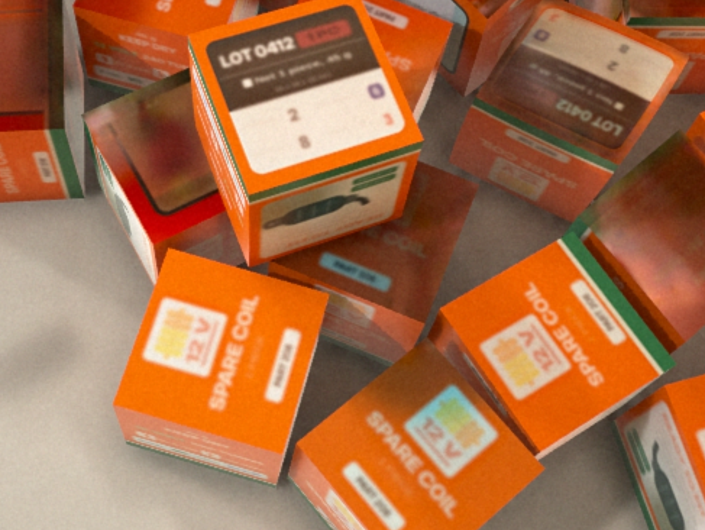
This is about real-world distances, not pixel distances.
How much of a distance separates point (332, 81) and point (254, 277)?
0.06m

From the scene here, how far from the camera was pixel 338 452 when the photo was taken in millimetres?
304

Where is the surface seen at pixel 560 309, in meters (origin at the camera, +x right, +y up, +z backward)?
(0.060, -0.013, -0.327)

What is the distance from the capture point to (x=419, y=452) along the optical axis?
12.08 inches

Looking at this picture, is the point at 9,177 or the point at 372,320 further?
the point at 9,177

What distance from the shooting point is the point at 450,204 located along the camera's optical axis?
0.34 meters

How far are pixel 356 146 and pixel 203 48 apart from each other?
1.89 inches

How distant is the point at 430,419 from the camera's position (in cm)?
31.1

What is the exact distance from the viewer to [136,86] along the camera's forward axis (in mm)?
384

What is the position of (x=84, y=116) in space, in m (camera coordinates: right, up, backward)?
(-0.080, 0.044, -0.334)

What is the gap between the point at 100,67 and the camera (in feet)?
1.24

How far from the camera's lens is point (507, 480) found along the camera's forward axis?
1.006 ft

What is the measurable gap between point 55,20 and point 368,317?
13.4cm

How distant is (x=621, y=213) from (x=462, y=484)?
0.10 m

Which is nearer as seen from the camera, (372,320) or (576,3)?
(372,320)

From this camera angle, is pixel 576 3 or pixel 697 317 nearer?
pixel 697 317

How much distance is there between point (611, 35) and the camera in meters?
0.36
